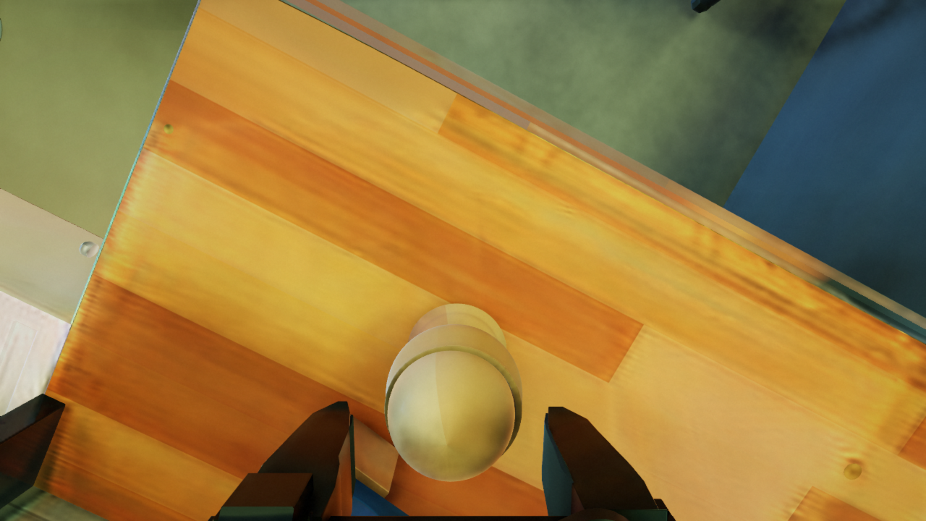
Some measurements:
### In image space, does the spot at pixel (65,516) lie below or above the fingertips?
below

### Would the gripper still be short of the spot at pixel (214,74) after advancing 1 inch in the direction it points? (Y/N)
Y

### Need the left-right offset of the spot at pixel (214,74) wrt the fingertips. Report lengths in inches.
left 3.8

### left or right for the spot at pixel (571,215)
right

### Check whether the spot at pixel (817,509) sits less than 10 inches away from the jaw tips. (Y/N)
Y

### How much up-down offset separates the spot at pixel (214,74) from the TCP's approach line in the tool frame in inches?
up 4.7

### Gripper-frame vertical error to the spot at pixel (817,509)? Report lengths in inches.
down 2.8

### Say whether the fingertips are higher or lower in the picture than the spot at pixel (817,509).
higher

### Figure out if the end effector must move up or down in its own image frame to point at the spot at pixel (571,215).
up

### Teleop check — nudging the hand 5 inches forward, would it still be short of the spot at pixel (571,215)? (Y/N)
N

